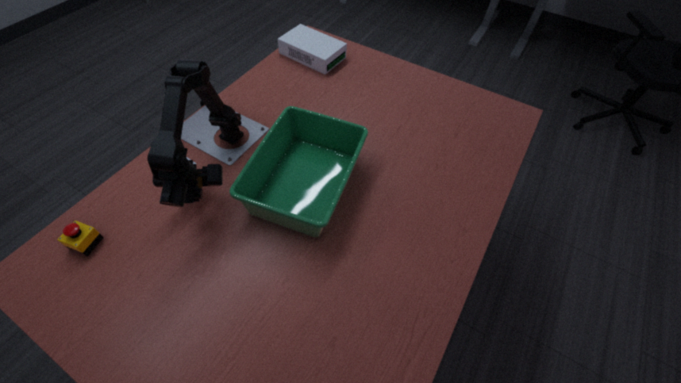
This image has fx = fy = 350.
Operator: Guess how far the stop button at (86, 240) is from the lens.
A. 43.6 cm B. 93.9 cm
Robot: B.
Operator: The green plastic bin at (282, 182) or pixel (439, 97), farther from camera?
A. the green plastic bin at (282, 182) B. pixel (439, 97)
Robot: B.
Operator: Can you estimate how far the green plastic bin at (282, 182) is from the stop button at (86, 240)?
A. 57.8 cm B. 28.1 cm C. 13.7 cm D. 6.6 cm
Robot: A.
Operator: depth from camera for pixel (357, 177)
A. 83.0 cm B. 169.5 cm C. 118.6 cm D. 242.3 cm
Robot: C.
Operator: Estimate the distance that separates pixel (439, 97) and pixel (158, 172).
A. 110.6 cm B. 10.5 cm C. 23.0 cm D. 50.4 cm
Robot: A.
